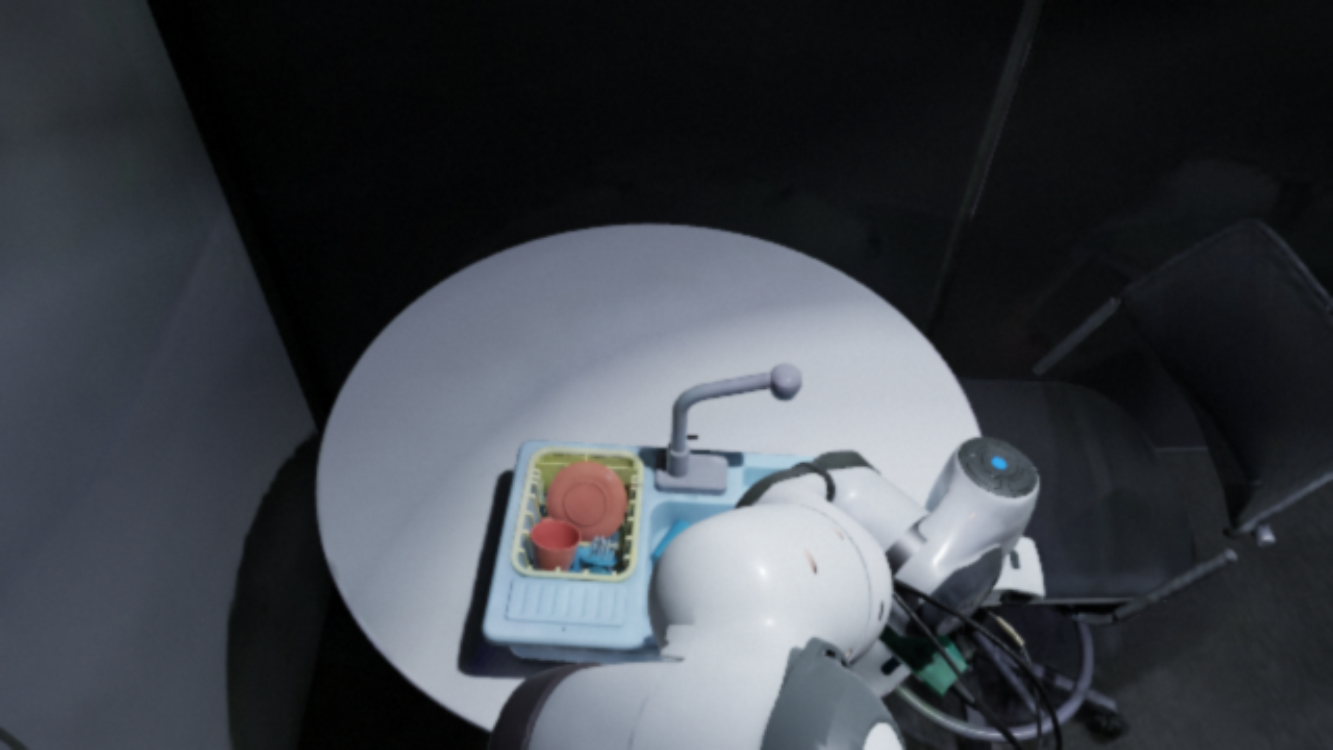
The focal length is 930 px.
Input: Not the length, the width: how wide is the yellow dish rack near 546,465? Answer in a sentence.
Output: It's about 14.1 centimeters across.
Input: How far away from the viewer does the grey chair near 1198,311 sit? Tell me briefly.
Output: Roughly 150.6 centimeters.
